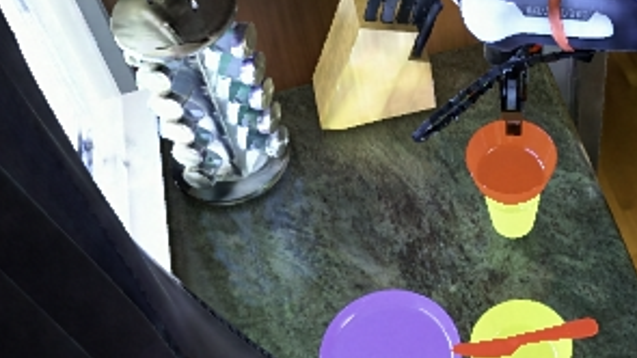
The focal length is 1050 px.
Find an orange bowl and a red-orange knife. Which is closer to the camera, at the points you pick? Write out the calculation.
Orange bowl: pixel (506, 169), depth ≈ 141.9 cm
Red-orange knife: pixel (493, 352), depth ≈ 123.5 cm
Depths: 123.5 < 141.9
Closer: red-orange knife
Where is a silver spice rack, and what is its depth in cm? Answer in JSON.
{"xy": [154, 11], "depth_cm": 134.9}
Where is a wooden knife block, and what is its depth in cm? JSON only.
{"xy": [363, 87], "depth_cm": 156.2}
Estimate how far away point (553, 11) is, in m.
1.05
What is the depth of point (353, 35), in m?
1.49
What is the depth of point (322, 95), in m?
1.62
